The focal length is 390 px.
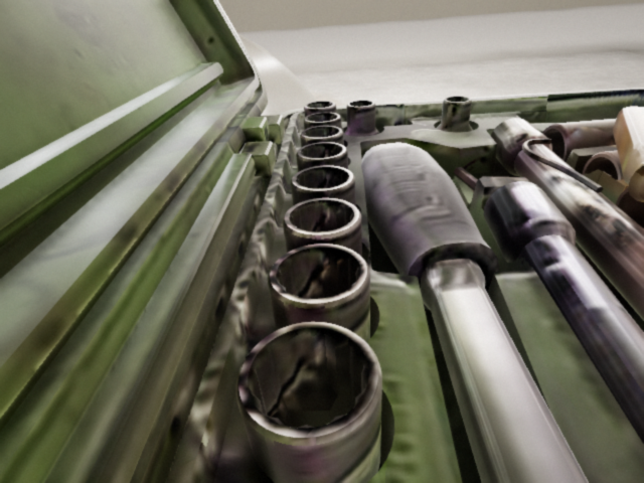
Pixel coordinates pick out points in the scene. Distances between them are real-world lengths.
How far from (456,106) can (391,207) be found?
0.108m

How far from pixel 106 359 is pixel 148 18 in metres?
0.165

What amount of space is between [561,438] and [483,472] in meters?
0.015

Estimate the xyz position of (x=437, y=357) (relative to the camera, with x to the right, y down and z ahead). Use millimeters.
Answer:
(34, 35, 117)

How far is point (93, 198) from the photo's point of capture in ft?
0.348

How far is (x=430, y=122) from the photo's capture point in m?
0.236

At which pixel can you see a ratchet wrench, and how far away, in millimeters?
(434,210), 130 millimeters

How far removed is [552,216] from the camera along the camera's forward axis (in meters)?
0.123

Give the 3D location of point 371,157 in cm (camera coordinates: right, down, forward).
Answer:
(2.3, -3.9, 18.1)

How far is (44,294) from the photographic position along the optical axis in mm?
68

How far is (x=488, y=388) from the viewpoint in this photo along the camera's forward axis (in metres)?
0.078

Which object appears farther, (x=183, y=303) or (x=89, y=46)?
(x=89, y=46)

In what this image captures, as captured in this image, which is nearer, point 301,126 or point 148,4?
point 148,4

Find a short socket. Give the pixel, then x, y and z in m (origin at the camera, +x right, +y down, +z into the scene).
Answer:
(300, 399), at (-0.005, 0.035, 0.088)

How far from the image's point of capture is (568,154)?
0.618 feet

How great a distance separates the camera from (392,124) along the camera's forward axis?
253mm

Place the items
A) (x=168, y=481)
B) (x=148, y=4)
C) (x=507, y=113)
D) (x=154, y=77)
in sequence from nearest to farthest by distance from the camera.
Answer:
(x=168, y=481) < (x=154, y=77) < (x=148, y=4) < (x=507, y=113)

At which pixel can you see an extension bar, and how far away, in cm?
(543, 226), 12.1 cm

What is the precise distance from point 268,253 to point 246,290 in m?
0.026

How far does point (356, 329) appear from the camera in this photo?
9.4cm
